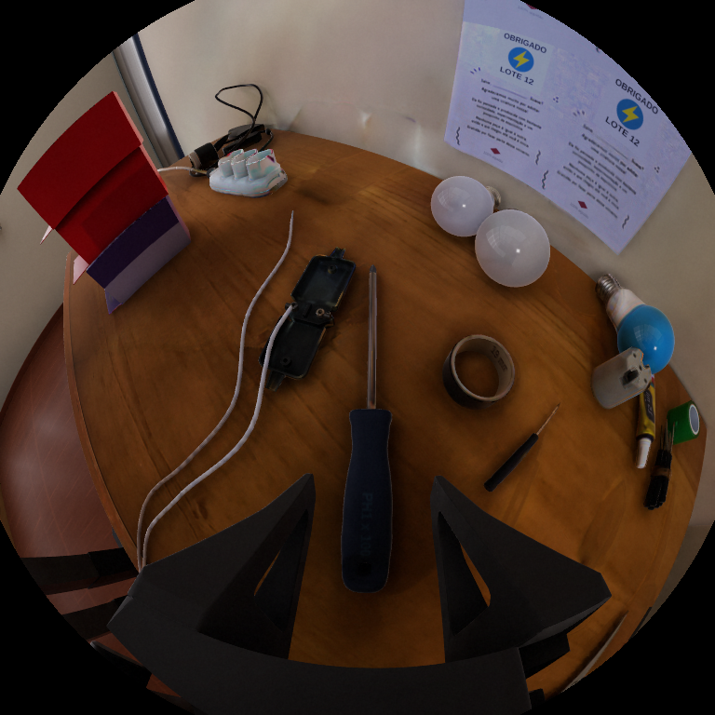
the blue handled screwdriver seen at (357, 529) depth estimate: 10.7 centimeters
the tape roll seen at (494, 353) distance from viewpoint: 15.6 centimeters
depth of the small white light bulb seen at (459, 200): 17.0 centimeters
